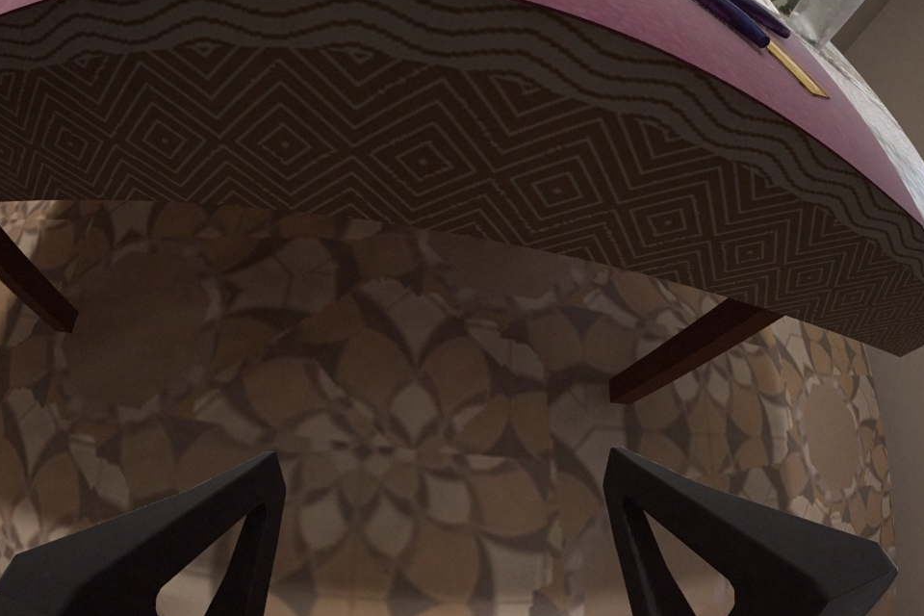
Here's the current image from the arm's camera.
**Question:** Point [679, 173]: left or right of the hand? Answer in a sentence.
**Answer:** Relative to the end effector, point [679, 173] falls on the right.

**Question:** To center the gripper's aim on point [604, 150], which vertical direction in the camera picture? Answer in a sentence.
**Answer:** In image space, the end effector points at point [604, 150] after moving up.

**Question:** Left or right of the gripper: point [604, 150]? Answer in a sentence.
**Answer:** Aligning the TCP with point [604, 150] requires a shift to the right.

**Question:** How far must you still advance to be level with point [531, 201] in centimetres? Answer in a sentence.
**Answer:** In the pointing direction, the distance still to close between the jaws and point [531, 201] is 18.2 cm.

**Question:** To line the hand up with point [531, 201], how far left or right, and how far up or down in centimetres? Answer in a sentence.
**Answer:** You point straight at point [531, 201] after moving 5.4 cm right and 5.2 cm up.

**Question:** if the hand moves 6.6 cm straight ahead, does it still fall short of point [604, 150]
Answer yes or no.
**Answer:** yes

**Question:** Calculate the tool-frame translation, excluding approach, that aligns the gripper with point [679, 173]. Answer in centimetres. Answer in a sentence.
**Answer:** The alignment correction needed for point [679, 173] in the end effector's frame is 13.5 cm right and 7.7 cm up.

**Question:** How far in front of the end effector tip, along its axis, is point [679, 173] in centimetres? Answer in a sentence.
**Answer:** The gripper's remaining advance to be level with point [679, 173] is 15.1 cm.

